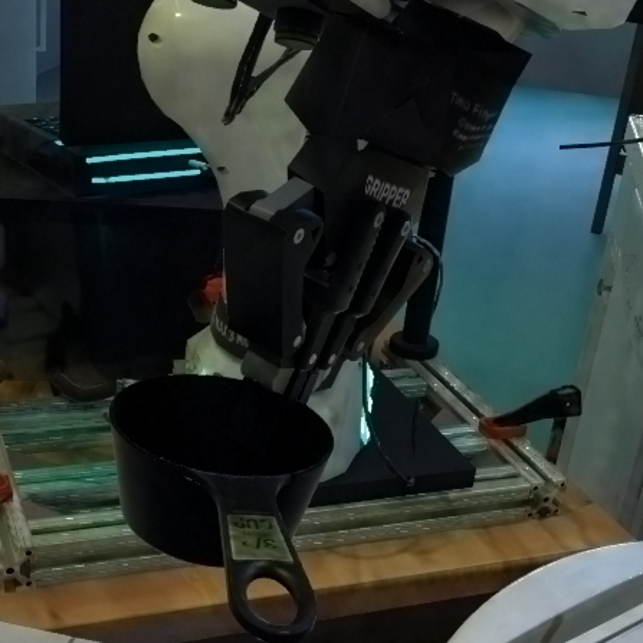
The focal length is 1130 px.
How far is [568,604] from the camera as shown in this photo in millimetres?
352

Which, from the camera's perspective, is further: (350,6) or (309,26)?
(309,26)

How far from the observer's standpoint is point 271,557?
1.055 ft

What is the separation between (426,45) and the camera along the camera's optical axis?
0.39 metres

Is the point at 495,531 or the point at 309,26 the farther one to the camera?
the point at 495,531

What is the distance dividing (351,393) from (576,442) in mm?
1182

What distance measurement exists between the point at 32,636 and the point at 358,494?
379 mm

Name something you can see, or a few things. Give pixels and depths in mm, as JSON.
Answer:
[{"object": "black measuring cup", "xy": [256, 525], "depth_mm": 336}]

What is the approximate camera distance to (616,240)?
6.794 ft

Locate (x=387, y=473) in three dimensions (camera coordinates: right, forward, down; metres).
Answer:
(0.055, 0.946, 0.128)

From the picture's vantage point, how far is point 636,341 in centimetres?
155.3

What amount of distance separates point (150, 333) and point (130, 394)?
28.50 inches

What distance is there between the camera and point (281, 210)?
0.38m

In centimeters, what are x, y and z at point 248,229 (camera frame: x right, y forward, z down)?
(-2.5, 37.9, -3.1)

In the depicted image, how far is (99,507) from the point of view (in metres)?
0.93

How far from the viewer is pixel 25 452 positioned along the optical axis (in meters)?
1.02

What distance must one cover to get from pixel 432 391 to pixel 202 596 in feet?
1.26
